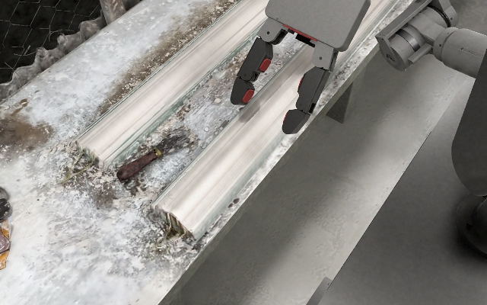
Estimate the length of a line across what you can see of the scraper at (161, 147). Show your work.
Actual span ≈ 19.7 cm
Endpoints: (116, 175), (191, 130)
Span in pixels = √((191 − 116)² + (175 − 130)²) = 87 px
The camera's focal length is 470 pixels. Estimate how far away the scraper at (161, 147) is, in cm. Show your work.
Distance from the camera = focal length × actual span ÷ span in pixels = 470 × 19.7 ÷ 87 = 106.4 cm
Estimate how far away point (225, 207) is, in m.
0.97
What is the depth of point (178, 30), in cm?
129.5
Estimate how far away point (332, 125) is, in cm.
218.7
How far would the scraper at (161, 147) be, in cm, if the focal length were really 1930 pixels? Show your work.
Distance from the camera = focal length × actual span ÷ span in pixels = 1930 × 19.7 ÷ 87 = 437.0 cm
